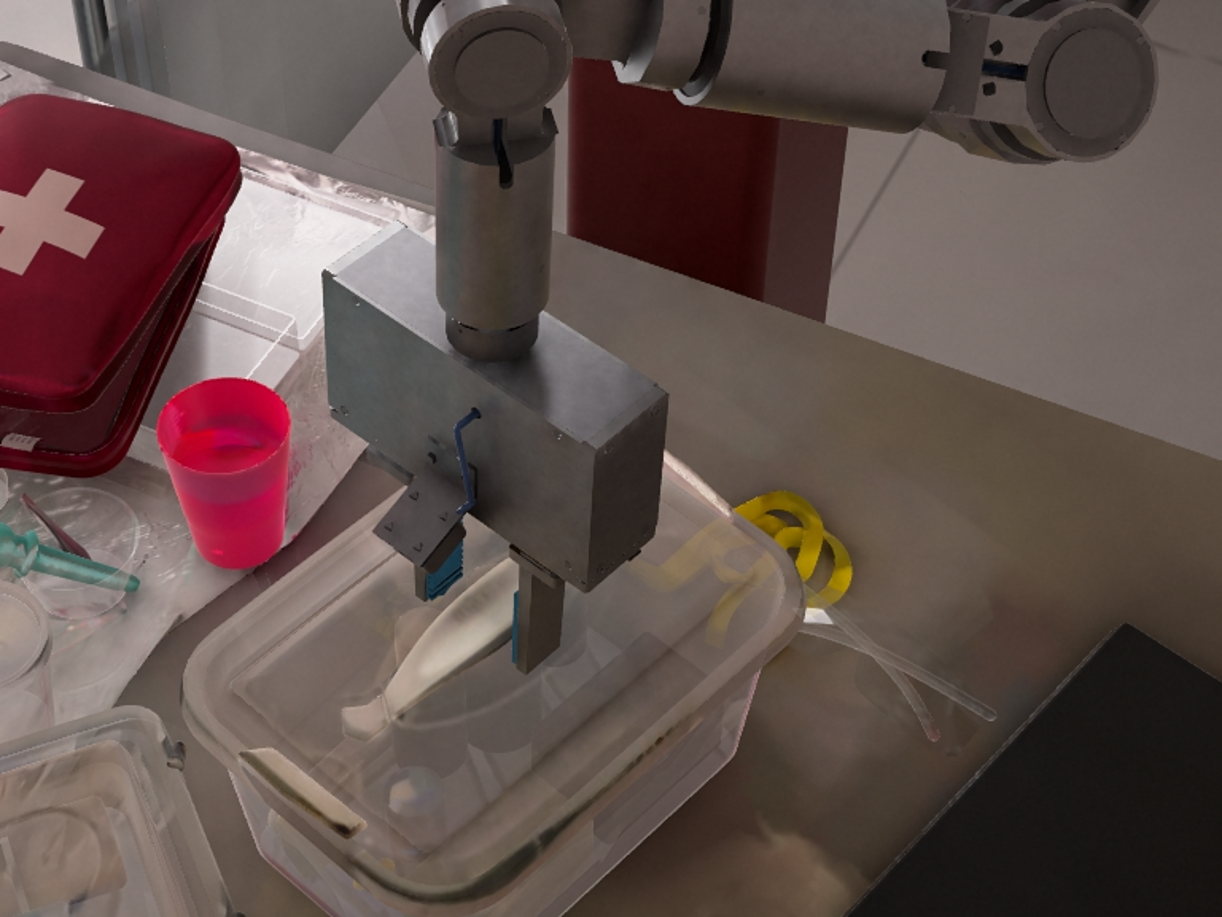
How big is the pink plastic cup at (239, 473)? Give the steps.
Actual span: about 9.8 cm
Edge pixels: (206, 380), (270, 558)
Span in the image = sqrt((270 - 206)^2 + (558 - 380)^2) = 189 px
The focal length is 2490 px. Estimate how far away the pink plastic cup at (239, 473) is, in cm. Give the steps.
Depth = focal length * actual span / span in the image = 2490 * 9.8 / 189 = 129.1 cm
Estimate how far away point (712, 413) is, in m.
1.359
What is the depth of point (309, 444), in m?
1.336
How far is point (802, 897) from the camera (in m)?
1.157
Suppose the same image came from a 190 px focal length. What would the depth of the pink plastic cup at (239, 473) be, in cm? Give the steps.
Depth = focal length * actual span / span in the image = 190 * 9.8 / 189 = 9.9 cm
